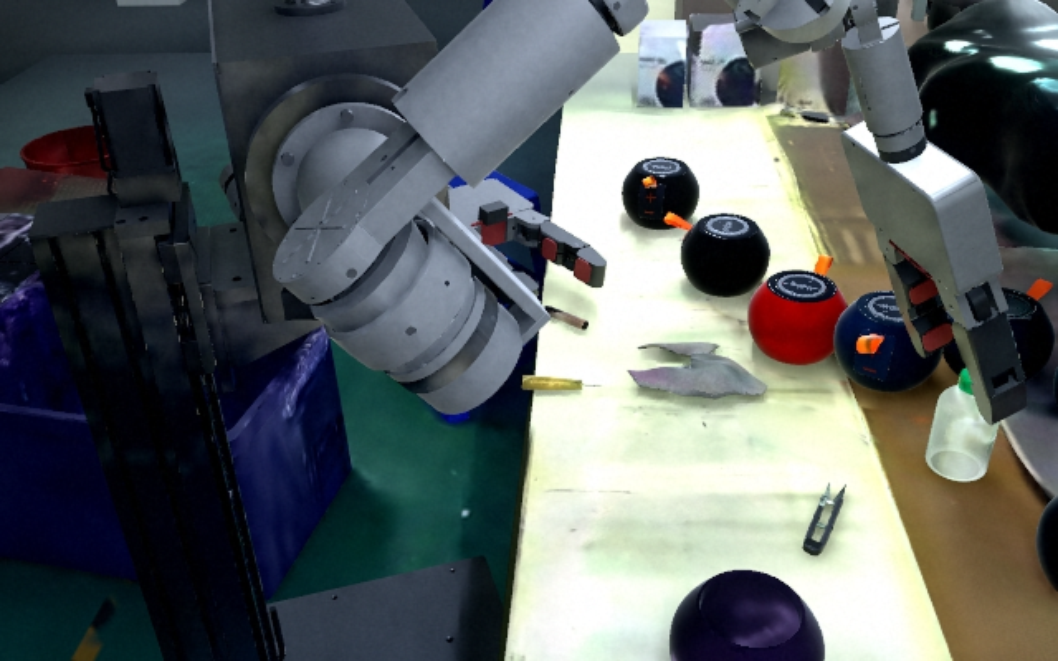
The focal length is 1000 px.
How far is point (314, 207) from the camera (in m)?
0.640
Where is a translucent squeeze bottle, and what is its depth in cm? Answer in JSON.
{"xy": [951, 428], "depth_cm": 107.8}
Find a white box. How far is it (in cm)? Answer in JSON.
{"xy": [667, 48], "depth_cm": 216.6}
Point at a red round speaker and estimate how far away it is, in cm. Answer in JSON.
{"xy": [781, 309], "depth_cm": 129.5}
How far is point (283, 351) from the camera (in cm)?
241.9
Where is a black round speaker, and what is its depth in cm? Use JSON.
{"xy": [738, 260], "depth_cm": 144.6}
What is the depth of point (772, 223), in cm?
171.1
